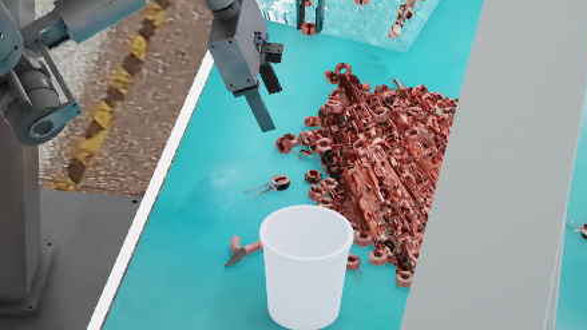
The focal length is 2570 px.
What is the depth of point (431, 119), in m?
3.969
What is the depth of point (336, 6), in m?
4.323
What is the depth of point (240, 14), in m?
3.713
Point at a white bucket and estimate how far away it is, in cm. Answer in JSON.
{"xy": [302, 246], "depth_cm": 363.9}
